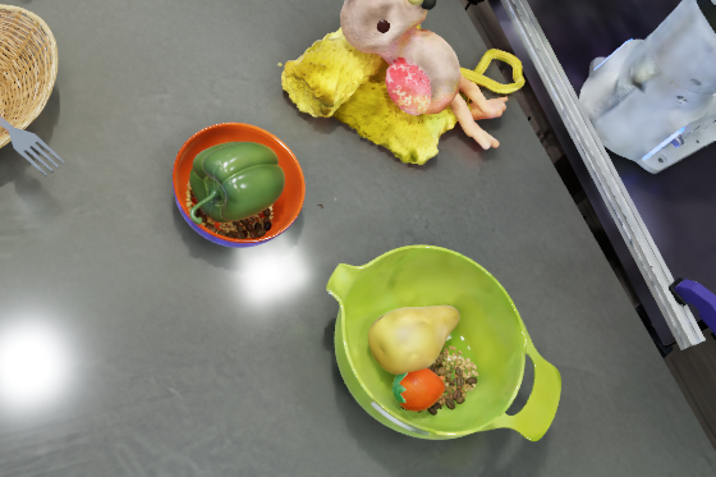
Q1. Is the breadth of the pear at pixel (404, 328) smaller than 4cm? Yes or no?
A1. No.

Q2. Measure the pink plush toy at pixel (428, 67) to the green bowl at pixel (437, 283), straight line. No need to be exact.
A2. 24cm.

Q3. Give me the width of the green bell pepper, please. No need to be exact.
A3. 10cm.

